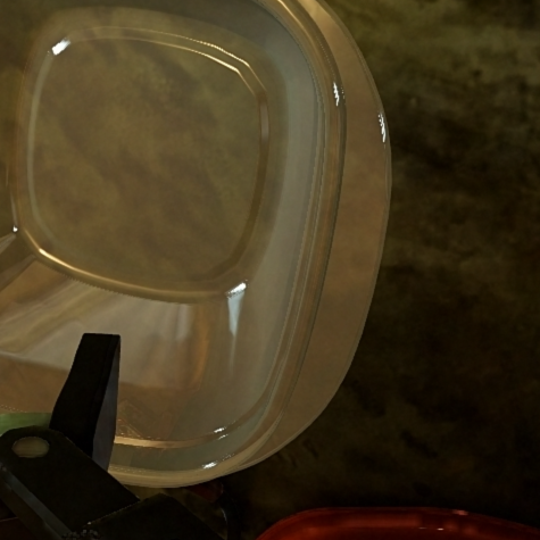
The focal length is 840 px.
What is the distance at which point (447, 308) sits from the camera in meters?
0.30

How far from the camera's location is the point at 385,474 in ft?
1.08

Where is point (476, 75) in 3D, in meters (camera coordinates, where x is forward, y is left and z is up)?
(0.278, -0.067, 0.063)

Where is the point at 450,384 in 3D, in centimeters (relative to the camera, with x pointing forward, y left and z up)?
(31.4, -6.6, -4.2)

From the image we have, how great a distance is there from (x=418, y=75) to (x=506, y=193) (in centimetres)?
5.0

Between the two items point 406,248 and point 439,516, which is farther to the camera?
point 439,516

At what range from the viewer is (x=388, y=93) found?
28.4 centimetres

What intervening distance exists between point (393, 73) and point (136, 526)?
22.1 centimetres

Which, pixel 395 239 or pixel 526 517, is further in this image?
pixel 526 517

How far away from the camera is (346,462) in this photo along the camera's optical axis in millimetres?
331

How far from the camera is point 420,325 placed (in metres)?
0.31

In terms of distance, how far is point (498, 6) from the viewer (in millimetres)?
270

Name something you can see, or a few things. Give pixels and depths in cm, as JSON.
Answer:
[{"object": "clear plastic bowl", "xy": [139, 76], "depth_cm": 29.2}]

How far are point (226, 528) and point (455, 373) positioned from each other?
116 millimetres

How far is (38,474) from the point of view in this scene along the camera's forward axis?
4.05 inches

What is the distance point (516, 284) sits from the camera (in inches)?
11.74

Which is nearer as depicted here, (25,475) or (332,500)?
(25,475)

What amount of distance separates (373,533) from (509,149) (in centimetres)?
15.2
